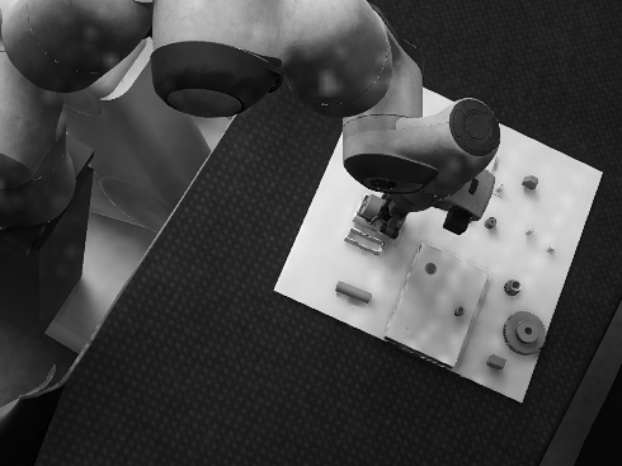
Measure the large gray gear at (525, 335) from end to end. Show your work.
Physical span ≈ 6.2 cm
Edges: (512, 315), (536, 351)
Span in the image = √((536 − 512)² + (351 − 315)²) = 43 px
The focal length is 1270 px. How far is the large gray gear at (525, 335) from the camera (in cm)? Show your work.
Depth = focal length × physical span ÷ span in the image = 1270 × 6.2 ÷ 43 = 183.1 cm
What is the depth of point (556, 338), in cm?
182.5
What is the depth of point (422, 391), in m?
1.761
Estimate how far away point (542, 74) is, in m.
1.936
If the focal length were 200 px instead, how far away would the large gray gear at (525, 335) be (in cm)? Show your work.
Depth = focal length × physical span ÷ span in the image = 200 × 6.2 ÷ 43 = 28.8 cm
